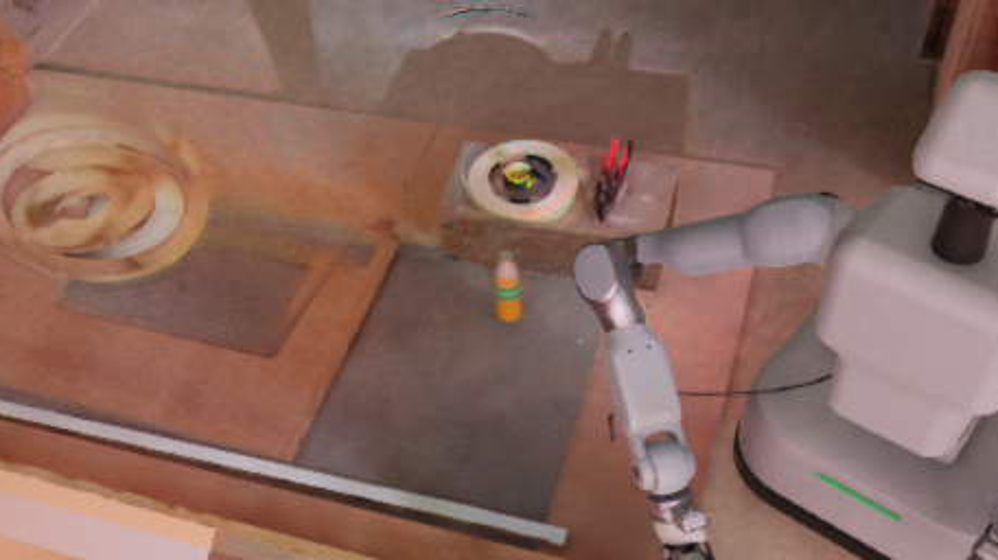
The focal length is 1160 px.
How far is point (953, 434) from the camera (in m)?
1.799
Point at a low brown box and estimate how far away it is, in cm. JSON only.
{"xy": [473, 226], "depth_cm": 272.3}
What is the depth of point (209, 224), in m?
3.026
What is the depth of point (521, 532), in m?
2.301
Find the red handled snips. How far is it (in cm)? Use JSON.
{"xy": [611, 191], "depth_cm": 263.8}
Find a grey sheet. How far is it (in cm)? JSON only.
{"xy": [445, 429], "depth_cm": 250.7}
